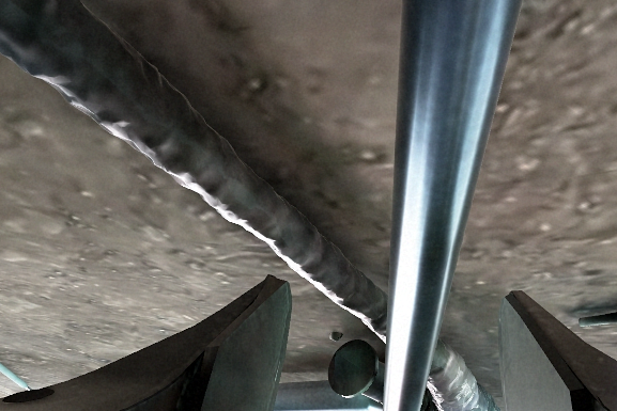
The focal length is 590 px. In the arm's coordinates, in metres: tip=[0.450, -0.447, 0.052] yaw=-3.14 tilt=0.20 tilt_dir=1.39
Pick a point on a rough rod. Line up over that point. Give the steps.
Rough rod: pixel (39, 15)
Where the gripper would land: (396, 239)
Error right in the image ≈ -0.071 m
Error up in the image ≈ 0.048 m
Image right, in the arm's axes = (cos(yaw), sin(yaw)) = (cos(-3.14), sin(-3.14)) = (-1.000, -0.002)
Image up, in the arm's axes = (-sin(yaw), cos(yaw)) = (0.002, -1.000)
Move = error right · image right + error up · image up = -0.071 · (-1.000, -0.002) + 0.048 · (0.002, -1.000) = (0.071, -0.048) m
Goal = tip + move = (0.450, -0.447) + (0.071, -0.048) = (0.521, -0.495) m
Length of the move = √(0.071² + (-0.048)²) = 0.086 m
Lined up to begin with (within 0.02 m)? 0.086 ≥ 0.02, so no
